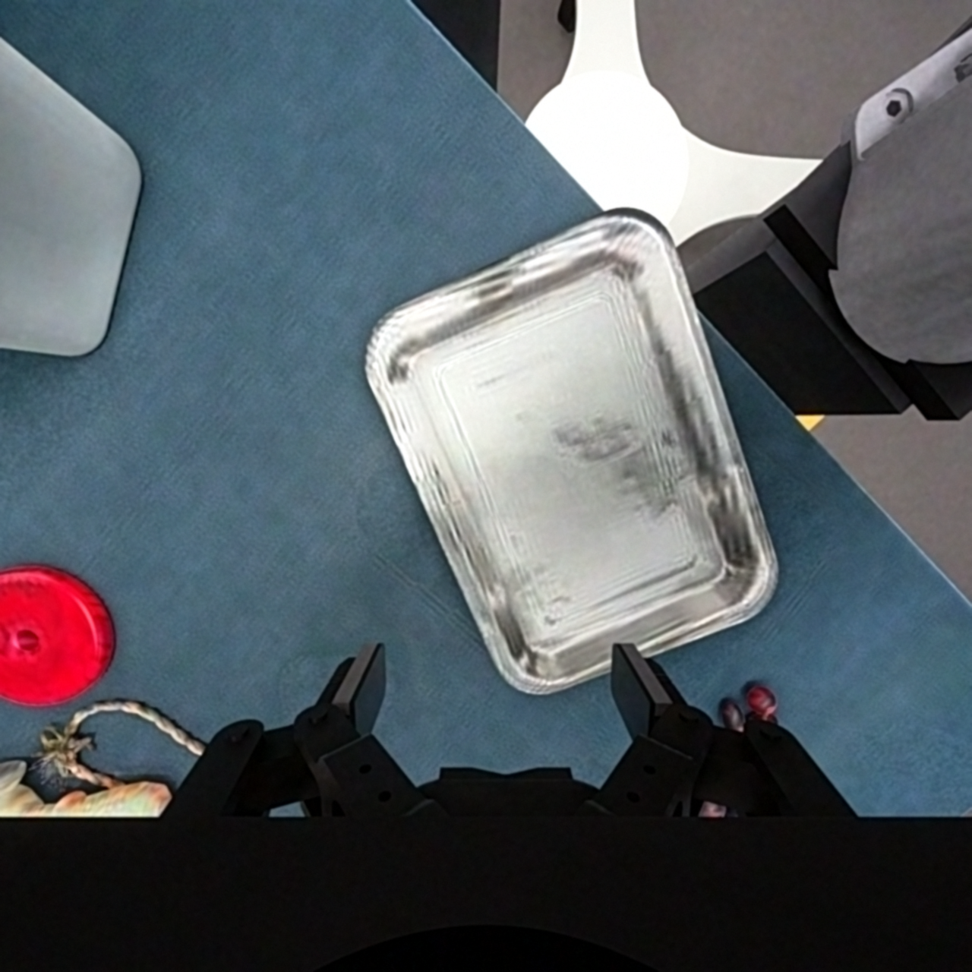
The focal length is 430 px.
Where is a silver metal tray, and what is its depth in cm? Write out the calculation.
Location: (541, 430)
Edges: (498, 259), (670, 648)
Size in the image = √((670 - 498)² + (648 - 259)²) = 425 px
Physical size ≈ 26.2 cm
Depth = focal length · physical size / size in the image = 430 · 26.2 / 425 = 26.5 cm
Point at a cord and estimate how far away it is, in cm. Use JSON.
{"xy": [61, 743], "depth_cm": 30.2}
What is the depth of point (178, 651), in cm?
30.1
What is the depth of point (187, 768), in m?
0.315
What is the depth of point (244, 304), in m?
0.267
